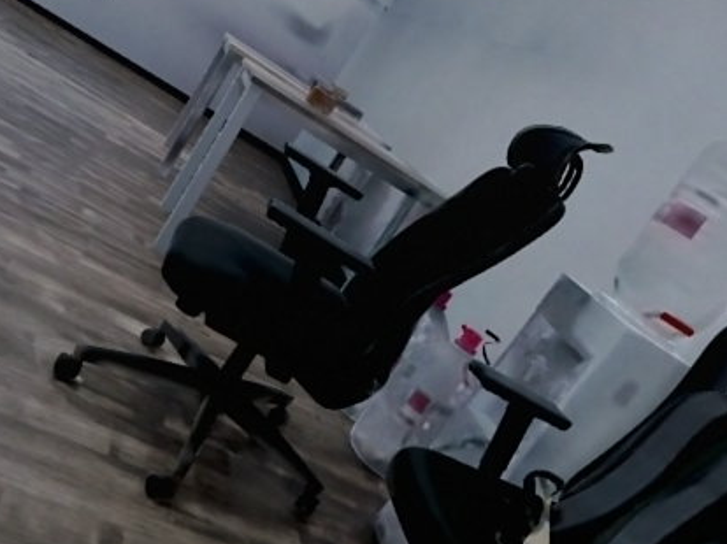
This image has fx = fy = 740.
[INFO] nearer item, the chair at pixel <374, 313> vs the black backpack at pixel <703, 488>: The black backpack
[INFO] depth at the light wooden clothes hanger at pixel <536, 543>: 1.27 metres
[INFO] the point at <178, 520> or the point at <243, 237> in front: The point at <178, 520>
